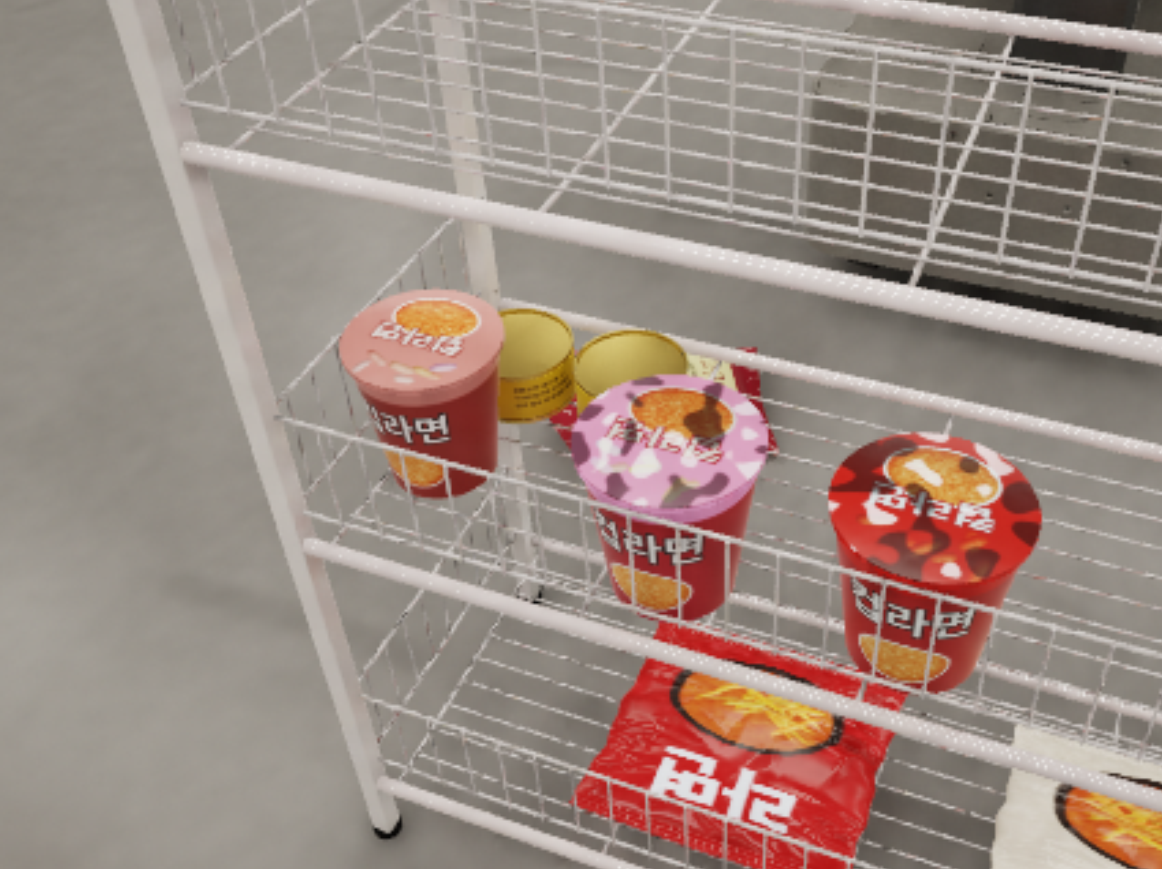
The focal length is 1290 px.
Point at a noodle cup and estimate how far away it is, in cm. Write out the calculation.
Location: (452, 397)
Opposite edges: (347, 373), (499, 383)
Size in the image = √((499 − 347)² + (383 − 373)²) = 152 px
Physical size ≈ 8.8 cm
Distance from the camera = focal length × physical size ÷ size in the image = 1290 × 8.8 ÷ 152 = 74.7 cm
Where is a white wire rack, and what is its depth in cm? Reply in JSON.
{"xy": [200, 214], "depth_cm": 61.4}
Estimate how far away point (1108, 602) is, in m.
1.15
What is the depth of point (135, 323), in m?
1.48
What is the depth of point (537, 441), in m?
1.32
